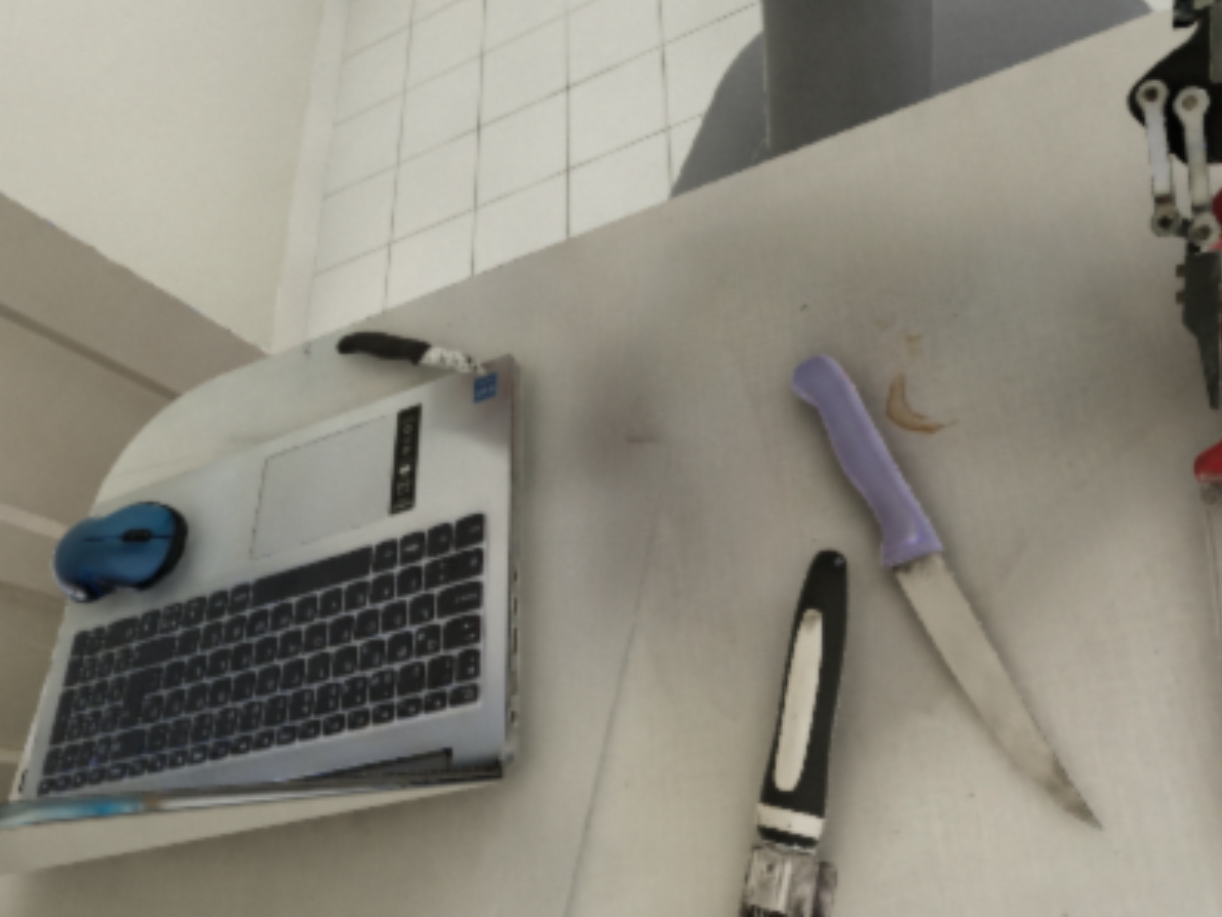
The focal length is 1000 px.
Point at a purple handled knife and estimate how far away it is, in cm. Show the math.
Position in the image: (860, 456)
Opposite edges: (803, 361), (1053, 803)
Apparent span = sqrt((1053 - 803)**2 + (803 - 361)**2) = 508 px
True span ~ 21.8 cm
Depth = focal length * true span / apparent span = 1000 * 21.8 / 508 = 42.9 cm
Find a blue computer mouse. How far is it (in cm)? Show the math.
Position in the image: (133, 533)
Opposite edges: (52, 572), (187, 533)
Apparent span = sqrt((187 - 52)**2 + (572 - 533)**2) = 141 px
True span ~ 8.9 cm
Depth = focal length * true span / apparent span = 1000 * 8.9 / 141 = 63.1 cm
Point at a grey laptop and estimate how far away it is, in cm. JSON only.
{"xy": [358, 573], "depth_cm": 56.3}
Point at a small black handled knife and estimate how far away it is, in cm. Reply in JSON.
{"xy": [383, 343], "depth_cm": 64.2}
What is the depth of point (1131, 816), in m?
0.360
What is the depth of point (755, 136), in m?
1.243
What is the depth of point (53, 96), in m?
1.592
